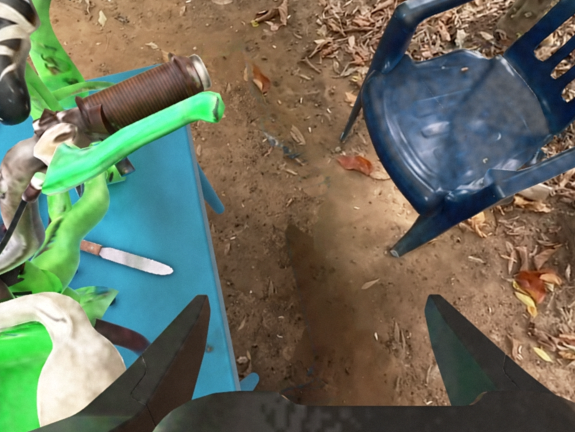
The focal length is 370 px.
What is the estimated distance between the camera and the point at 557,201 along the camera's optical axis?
124.0 cm

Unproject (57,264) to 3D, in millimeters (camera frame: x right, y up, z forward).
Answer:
(-235, -50, 380)

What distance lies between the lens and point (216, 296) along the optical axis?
1.971ft

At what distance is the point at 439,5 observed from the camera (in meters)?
0.863

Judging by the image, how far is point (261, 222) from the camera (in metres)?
1.332

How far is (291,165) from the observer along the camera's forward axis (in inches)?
54.31

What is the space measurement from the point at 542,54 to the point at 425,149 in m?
0.882

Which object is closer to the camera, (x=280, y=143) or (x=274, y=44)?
(x=280, y=143)

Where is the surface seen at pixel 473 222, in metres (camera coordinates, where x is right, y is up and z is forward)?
(0.651, -0.022, 1.265)

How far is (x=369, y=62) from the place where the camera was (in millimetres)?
1467

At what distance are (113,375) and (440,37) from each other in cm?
162.3

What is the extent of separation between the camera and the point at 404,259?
1257 mm

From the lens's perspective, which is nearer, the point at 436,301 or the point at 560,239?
the point at 436,301

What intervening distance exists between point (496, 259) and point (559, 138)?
0.506m

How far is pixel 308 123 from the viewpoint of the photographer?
4.663 feet

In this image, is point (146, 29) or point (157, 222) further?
point (146, 29)

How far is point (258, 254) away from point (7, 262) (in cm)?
102.9
